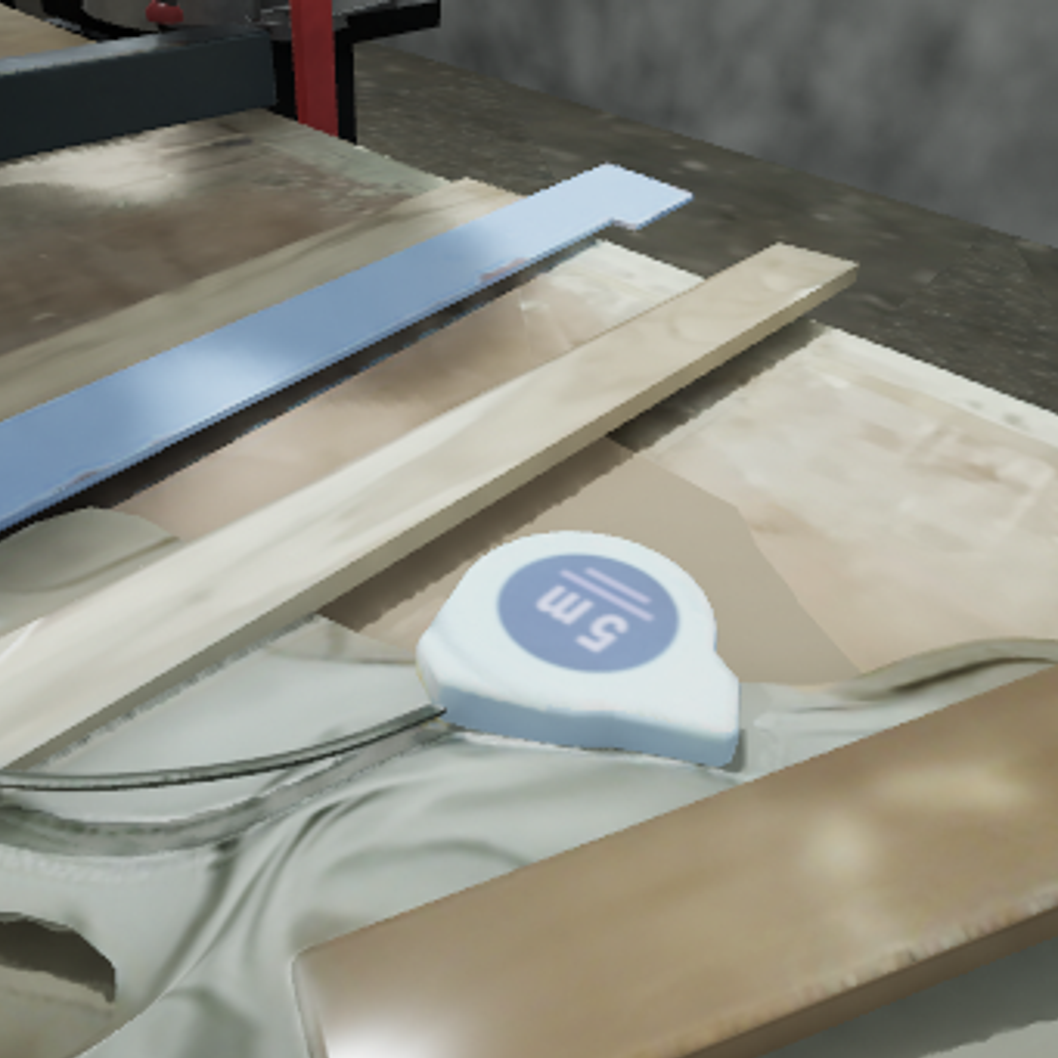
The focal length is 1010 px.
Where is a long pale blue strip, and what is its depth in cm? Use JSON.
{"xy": [125, 411], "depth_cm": 29.0}
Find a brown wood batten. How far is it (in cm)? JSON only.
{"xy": [1047, 758], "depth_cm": 16.6}
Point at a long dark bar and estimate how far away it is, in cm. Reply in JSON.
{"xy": [190, 66], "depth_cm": 50.4}
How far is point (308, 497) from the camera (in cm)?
26.0
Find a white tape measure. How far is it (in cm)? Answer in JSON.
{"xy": [640, 637], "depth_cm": 19.7}
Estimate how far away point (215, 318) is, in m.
0.34
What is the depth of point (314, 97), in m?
0.56
